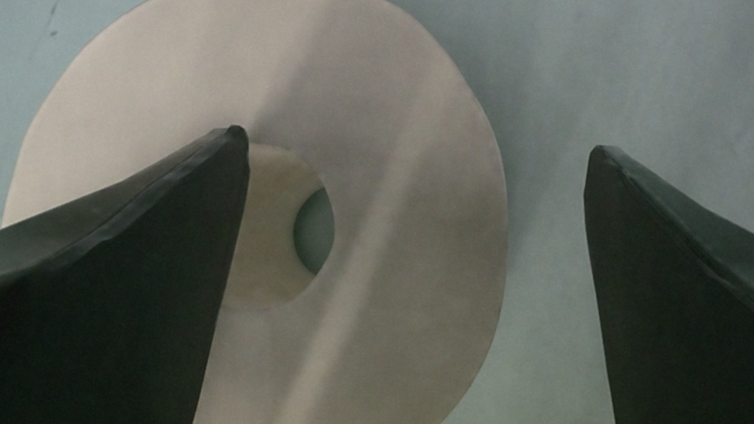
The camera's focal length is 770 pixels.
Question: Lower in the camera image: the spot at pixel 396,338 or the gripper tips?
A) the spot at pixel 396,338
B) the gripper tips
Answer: A

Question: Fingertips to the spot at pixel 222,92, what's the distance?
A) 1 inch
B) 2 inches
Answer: B

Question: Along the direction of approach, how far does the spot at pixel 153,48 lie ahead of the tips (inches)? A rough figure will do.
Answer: 1 inch

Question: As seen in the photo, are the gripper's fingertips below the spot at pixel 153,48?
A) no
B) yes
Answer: B

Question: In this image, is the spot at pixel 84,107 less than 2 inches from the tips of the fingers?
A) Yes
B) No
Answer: B

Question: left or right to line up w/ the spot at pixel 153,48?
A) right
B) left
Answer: B

